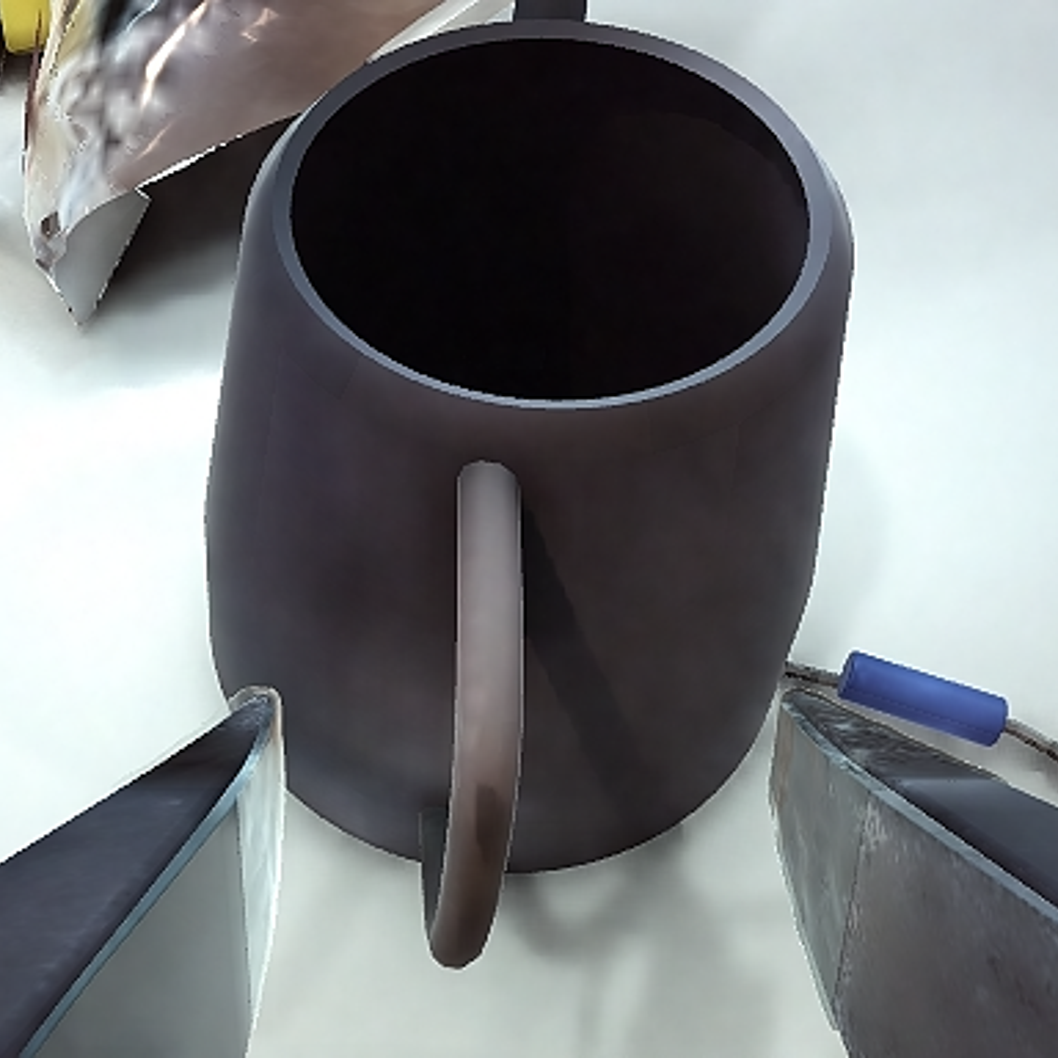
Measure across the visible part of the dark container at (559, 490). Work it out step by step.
Real span ~ 12.6 cm
Edges: (212, 442), (820, 526)
Apparent span = sqrt((820 - 212)**2 + (526 - 442)**2) = 614 px
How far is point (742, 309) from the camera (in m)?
0.268
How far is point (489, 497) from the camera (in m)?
0.175
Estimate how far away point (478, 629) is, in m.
0.166
